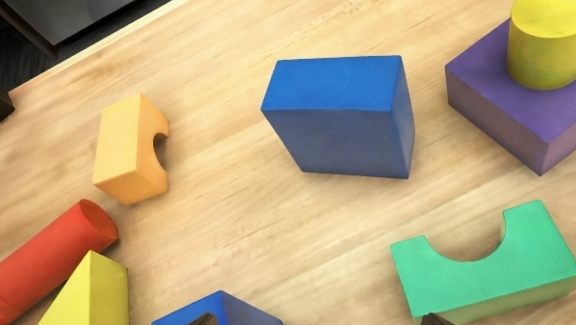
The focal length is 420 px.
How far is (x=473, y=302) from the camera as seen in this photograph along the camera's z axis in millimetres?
183

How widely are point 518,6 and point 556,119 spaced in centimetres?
6.1

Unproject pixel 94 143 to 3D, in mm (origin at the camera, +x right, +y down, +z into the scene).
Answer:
(-180, -18, 397)

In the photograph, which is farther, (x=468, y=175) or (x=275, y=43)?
(x=275, y=43)

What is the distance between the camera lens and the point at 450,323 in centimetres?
9.2

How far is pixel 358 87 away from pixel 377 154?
1.89 inches

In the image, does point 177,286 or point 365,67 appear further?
point 177,286

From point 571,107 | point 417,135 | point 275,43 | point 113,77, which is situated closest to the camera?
point 571,107

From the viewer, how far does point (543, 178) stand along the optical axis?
235 millimetres

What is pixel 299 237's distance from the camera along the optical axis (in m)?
0.273

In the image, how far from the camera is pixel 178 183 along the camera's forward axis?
33.4 cm

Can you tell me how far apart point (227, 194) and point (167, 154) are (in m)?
0.078

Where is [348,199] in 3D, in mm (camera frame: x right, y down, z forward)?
(40, 24, 274)

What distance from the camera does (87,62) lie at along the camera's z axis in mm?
474

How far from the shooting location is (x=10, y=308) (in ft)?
0.989

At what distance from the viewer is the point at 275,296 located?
0.847 feet

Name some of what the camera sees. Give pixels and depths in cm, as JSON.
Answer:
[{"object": "light orange arch block", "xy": [136, 160], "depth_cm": 30.6}, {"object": "blue block", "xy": [327, 109], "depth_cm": 21.9}, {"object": "green arch block", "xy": [531, 231], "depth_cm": 18.8}, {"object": "yellow cylinder", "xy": [559, 20], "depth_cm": 19.7}]

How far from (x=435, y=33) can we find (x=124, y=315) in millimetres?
303
